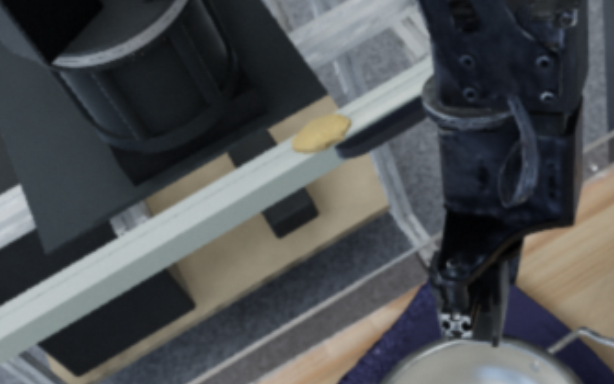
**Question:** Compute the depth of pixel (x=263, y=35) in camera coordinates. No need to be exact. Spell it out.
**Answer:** Fifty-eight centimetres

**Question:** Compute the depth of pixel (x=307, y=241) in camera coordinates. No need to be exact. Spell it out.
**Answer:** One hundred twelve centimetres

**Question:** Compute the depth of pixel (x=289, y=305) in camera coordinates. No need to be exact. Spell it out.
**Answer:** One hundred eighteen centimetres

